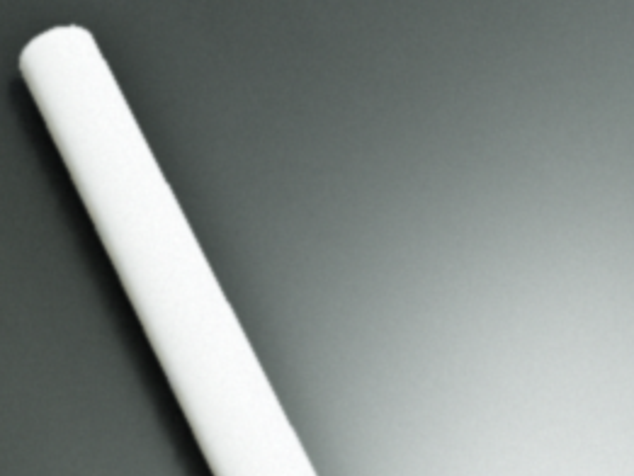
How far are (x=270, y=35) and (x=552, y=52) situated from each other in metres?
0.058

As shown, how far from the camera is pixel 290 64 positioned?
244 mm

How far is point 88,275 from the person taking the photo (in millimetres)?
217

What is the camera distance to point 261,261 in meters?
0.224

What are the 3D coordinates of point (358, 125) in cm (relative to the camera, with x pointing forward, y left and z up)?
(24.0, -0.8, 2.2)

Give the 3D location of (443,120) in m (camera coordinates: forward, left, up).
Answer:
(0.244, -0.025, 0.023)

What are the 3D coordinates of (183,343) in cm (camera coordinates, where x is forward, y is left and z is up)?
(19.8, 2.3, -1.8)

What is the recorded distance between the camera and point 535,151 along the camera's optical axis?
0.799 feet

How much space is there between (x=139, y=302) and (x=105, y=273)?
17 mm

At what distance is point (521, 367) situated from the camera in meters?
0.222

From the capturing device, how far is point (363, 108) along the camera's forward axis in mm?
242

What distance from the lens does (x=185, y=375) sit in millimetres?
197

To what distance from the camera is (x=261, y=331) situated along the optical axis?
0.713 ft

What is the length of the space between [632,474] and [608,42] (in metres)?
0.092

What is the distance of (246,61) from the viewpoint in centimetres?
24.3
